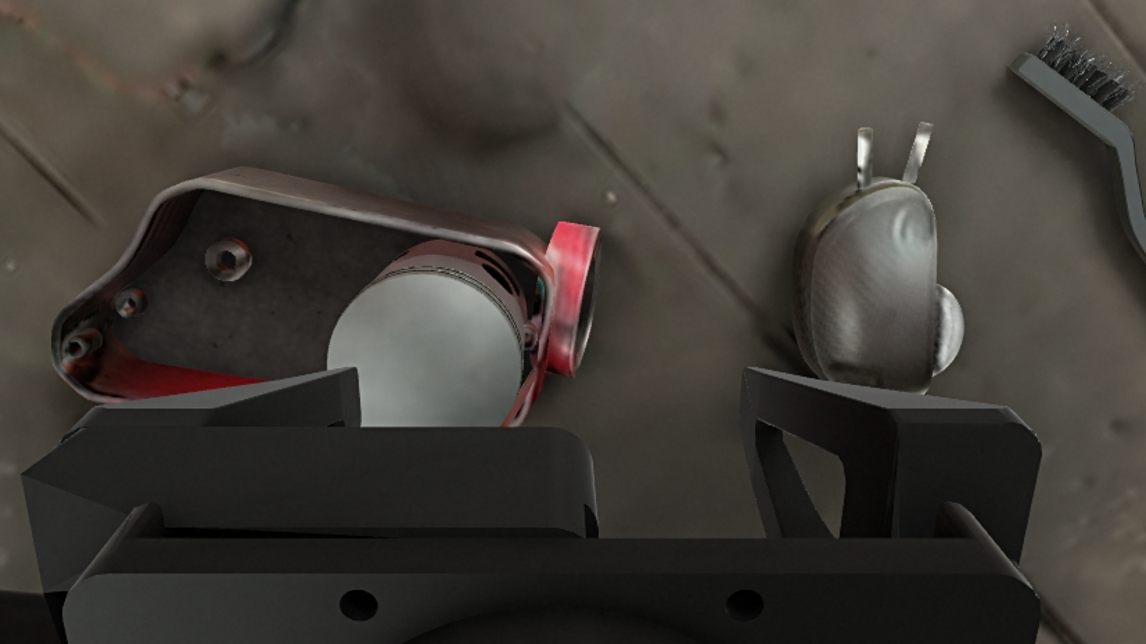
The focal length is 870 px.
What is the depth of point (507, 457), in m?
0.108
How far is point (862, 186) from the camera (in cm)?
33.8
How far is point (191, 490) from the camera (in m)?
0.106
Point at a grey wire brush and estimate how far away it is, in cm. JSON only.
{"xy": [1114, 141], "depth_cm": 34.3}
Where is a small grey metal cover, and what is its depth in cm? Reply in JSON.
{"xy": [841, 247], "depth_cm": 33.6}
